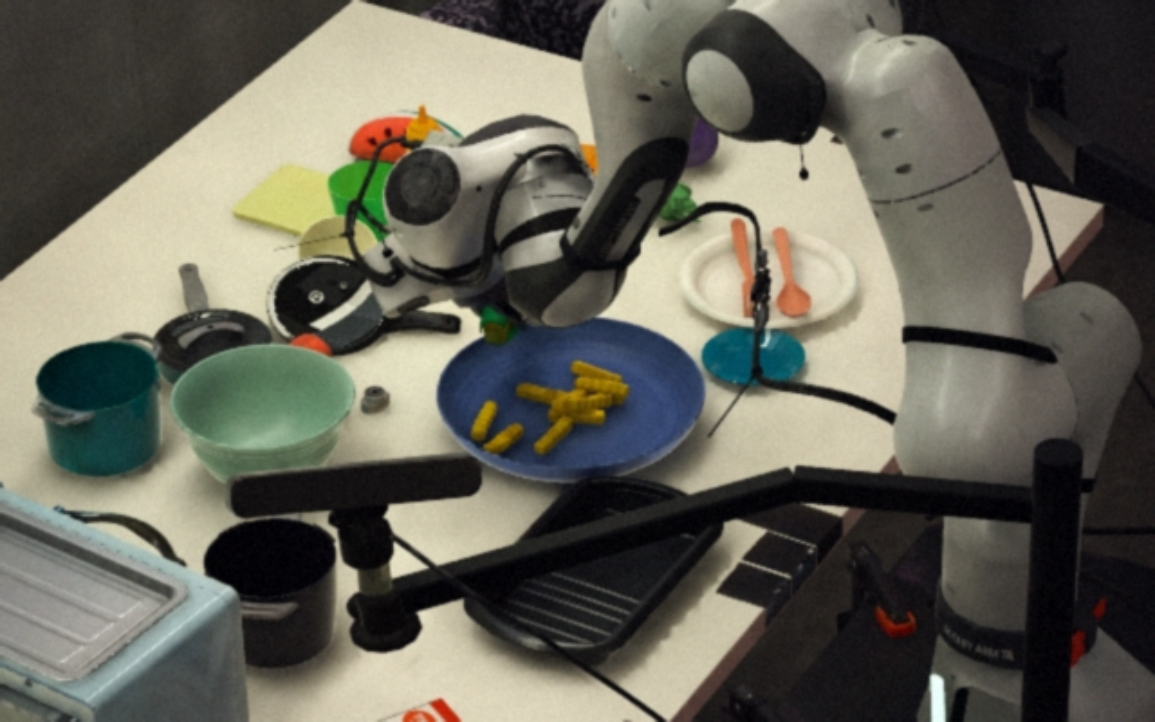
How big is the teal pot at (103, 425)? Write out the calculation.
True size ≈ 11.8 cm
Edge pixels: (32, 404), (160, 404)
Apparent size = 160 - 32 = 128 px
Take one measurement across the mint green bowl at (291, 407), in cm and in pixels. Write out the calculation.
True size ≈ 16.2 cm
Edge pixels: (178, 424), (355, 392)
Apparent size = √((355 - 178)² + (424 - 392)²) = 180 px
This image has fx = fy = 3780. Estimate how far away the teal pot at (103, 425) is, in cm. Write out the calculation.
Depth = focal length × true size / apparent size = 3780 × 11.8 / 128 = 348.5 cm
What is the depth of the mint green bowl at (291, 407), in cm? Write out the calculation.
Depth = focal length × true size / apparent size = 3780 × 16.2 / 180 = 340.2 cm
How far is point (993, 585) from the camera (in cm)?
302.3
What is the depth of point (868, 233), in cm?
379.6
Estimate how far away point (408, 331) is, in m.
3.67
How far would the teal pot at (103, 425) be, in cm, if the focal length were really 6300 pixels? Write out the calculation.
Depth = focal length × true size / apparent size = 6300 × 11.8 / 128 = 580.8 cm
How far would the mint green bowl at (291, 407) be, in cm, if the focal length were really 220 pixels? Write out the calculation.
Depth = focal length × true size / apparent size = 220 × 16.2 / 180 = 19.8 cm
